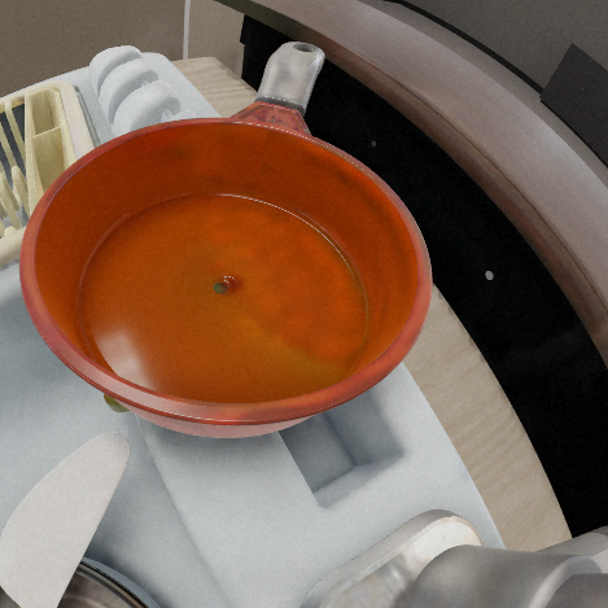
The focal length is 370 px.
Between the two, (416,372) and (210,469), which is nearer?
(210,469)

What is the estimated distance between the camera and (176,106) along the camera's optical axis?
5.04 inches

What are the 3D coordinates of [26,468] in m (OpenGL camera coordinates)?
(-0.111, -0.064, -0.106)

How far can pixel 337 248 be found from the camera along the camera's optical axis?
115 millimetres

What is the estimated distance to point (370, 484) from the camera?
8.4 centimetres

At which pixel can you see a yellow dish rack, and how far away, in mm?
(56,141), 125 mm

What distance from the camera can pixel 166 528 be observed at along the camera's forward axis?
110 millimetres

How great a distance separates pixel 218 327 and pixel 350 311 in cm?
3.7

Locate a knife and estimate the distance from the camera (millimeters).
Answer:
[40,567], 68 millimeters

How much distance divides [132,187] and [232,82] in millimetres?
303

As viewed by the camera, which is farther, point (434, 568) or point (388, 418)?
point (388, 418)

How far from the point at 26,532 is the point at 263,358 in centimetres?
8.9

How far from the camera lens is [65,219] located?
7.5 centimetres

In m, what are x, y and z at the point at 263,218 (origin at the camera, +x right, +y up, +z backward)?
(-0.012, 0.028, -0.116)

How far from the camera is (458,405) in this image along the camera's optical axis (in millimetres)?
196

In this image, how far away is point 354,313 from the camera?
0.10 m

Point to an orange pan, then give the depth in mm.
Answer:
(211, 224), 109 mm

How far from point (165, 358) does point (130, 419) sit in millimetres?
69

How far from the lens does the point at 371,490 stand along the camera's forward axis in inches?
3.25
